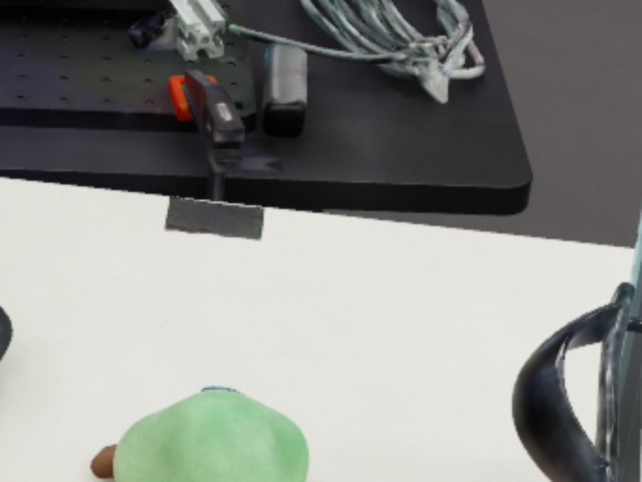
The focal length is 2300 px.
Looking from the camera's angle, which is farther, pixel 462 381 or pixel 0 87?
pixel 0 87

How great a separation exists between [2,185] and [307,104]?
25.8cm

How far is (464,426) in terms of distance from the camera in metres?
1.054

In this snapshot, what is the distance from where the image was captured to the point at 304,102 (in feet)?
4.415

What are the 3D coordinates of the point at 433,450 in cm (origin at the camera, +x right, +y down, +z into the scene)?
(5.0, 9.4, 103.7)

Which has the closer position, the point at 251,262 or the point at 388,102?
the point at 251,262

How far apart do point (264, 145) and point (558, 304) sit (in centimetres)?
26.3

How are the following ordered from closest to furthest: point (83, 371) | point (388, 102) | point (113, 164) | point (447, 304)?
1. point (83, 371)
2. point (447, 304)
3. point (113, 164)
4. point (388, 102)

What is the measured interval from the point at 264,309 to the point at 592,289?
169 mm

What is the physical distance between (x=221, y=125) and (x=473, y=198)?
0.162 m

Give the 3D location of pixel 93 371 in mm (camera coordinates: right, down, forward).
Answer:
(-105, 61, 1063)

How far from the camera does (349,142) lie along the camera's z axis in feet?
4.457

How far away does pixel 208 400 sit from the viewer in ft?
3.106

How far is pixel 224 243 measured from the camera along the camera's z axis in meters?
1.167

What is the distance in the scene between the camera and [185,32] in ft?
4.553

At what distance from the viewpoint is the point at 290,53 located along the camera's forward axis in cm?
138.9

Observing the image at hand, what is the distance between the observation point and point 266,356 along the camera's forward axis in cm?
108.6
